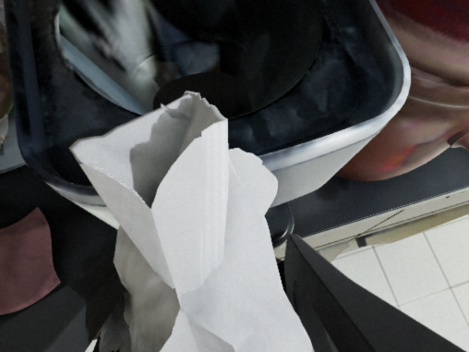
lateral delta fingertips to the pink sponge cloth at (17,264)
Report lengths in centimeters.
Left by 19.8 cm.
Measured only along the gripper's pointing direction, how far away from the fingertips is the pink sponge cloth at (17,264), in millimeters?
Approx. 168 mm.
